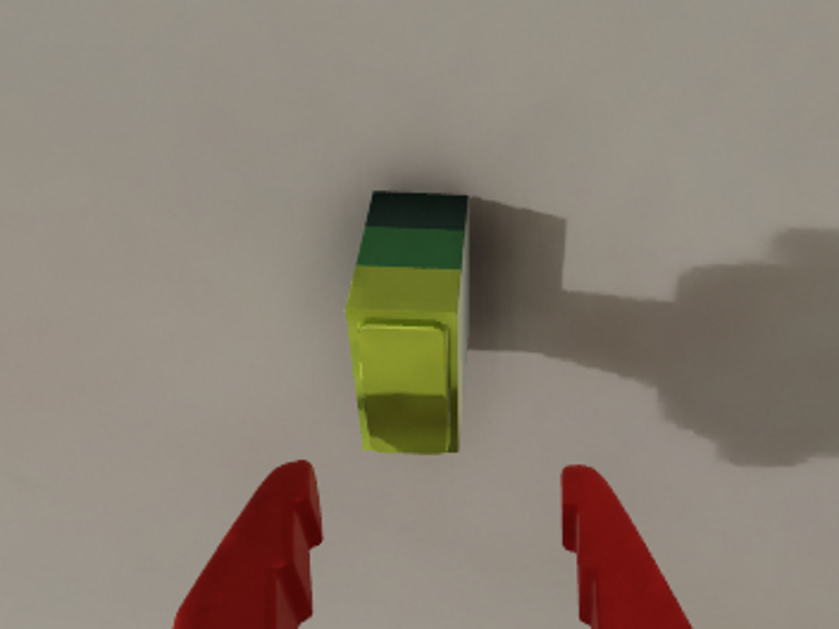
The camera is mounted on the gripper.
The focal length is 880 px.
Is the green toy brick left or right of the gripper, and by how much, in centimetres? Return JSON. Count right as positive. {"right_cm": -0.6}
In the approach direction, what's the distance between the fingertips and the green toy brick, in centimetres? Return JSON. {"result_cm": 1.8}
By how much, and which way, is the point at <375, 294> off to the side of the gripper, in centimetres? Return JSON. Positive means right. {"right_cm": -1.0}
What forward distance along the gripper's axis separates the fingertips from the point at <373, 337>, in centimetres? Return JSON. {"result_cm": 1.4}
